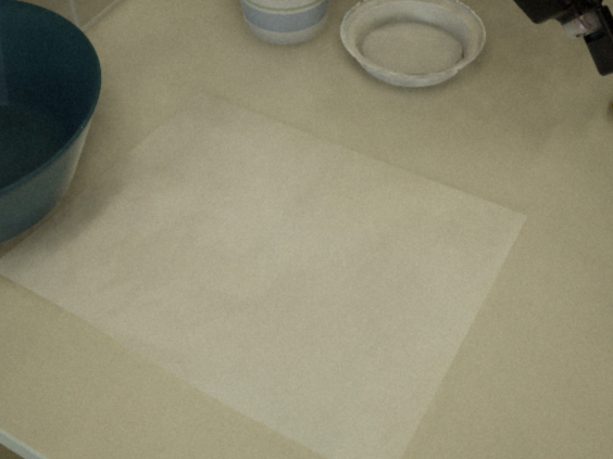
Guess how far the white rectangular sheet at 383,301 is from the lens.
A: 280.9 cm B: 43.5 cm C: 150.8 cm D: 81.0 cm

B

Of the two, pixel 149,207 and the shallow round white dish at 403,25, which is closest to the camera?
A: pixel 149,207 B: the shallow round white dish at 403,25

A

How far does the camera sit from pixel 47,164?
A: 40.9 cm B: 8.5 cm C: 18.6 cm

A

